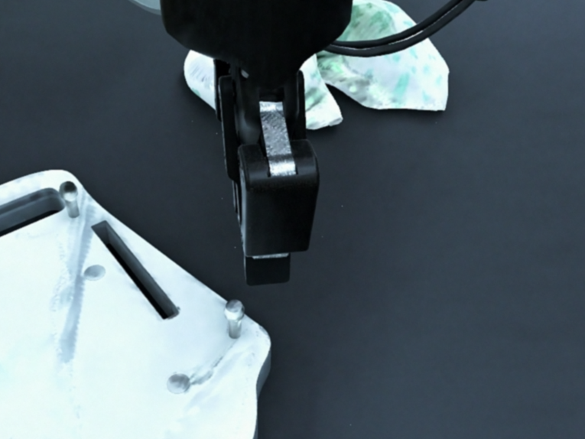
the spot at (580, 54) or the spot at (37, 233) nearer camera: the spot at (37, 233)
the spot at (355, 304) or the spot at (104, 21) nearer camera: the spot at (355, 304)
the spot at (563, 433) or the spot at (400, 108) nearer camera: the spot at (563, 433)
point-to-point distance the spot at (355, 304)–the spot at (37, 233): 21.1 cm
